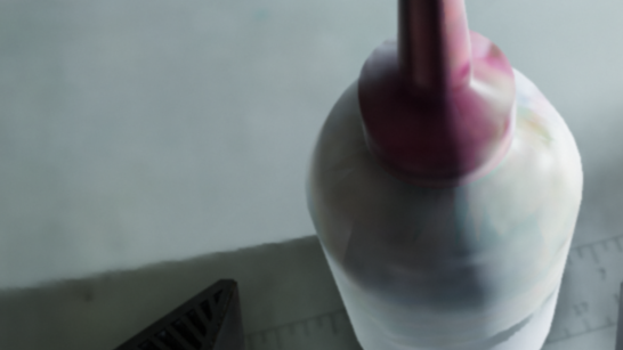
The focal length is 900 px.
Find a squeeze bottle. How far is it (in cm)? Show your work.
Location: (475, 325)
Endpoints: (320, 241), (573, 227)
Apparent span = sqrt((573 - 320)^2 + (241 - 227)^2) = 253 px
Physical span: about 4.2 cm
Depth = focal length * physical span / apparent span = 900 * 4.2 / 253 = 14.9 cm
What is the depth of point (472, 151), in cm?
12.9
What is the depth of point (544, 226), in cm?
14.3
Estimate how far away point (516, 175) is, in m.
0.139
